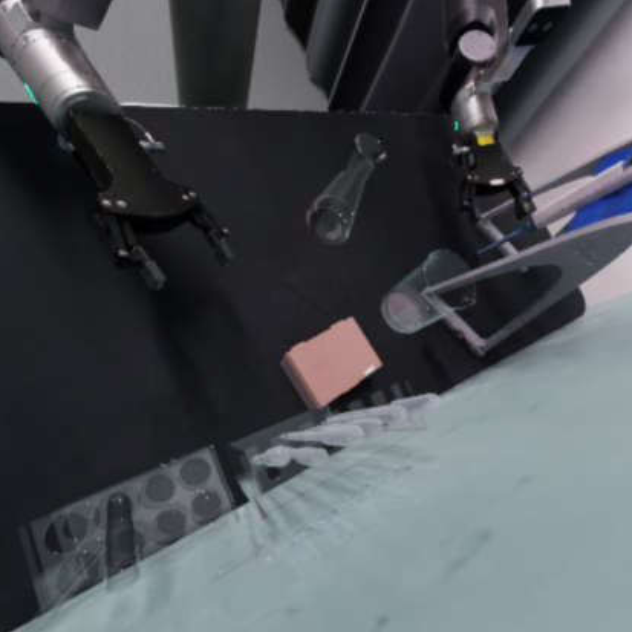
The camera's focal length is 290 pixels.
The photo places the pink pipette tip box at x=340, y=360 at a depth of 15.0 inches.
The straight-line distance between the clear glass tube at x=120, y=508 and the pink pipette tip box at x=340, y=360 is 10.9 inches.
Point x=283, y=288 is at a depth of 18.1 inches.
